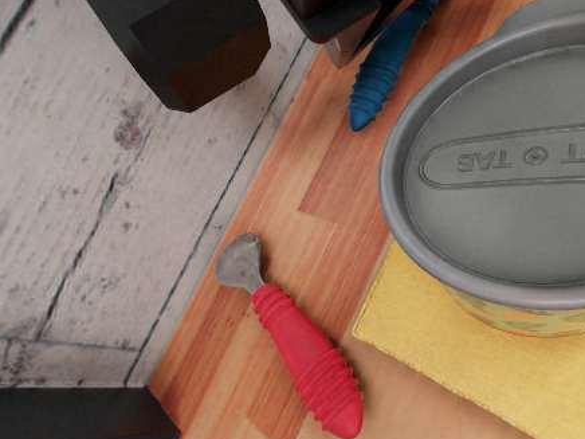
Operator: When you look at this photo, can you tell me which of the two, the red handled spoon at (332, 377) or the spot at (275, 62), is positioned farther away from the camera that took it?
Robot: The spot at (275, 62).
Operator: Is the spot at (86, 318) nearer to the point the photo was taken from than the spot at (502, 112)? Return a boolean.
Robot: False
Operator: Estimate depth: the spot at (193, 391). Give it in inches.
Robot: 7 inches.
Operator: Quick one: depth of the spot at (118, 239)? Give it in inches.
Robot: 7 inches.
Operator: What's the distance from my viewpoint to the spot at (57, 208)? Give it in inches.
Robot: 6 inches.
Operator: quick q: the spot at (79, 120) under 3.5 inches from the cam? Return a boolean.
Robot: False
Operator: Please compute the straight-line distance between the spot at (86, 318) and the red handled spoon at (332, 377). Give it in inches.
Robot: 5 inches.
